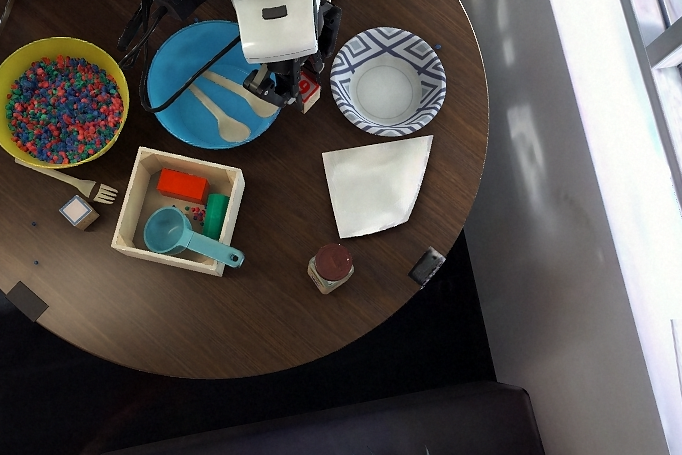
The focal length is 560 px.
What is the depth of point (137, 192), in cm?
71.3
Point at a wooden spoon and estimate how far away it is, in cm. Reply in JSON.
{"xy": [227, 127], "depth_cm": 72.0}
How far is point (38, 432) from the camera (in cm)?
167.6
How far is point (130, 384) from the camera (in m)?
1.713
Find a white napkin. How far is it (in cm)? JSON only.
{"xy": [373, 205], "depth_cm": 75.2}
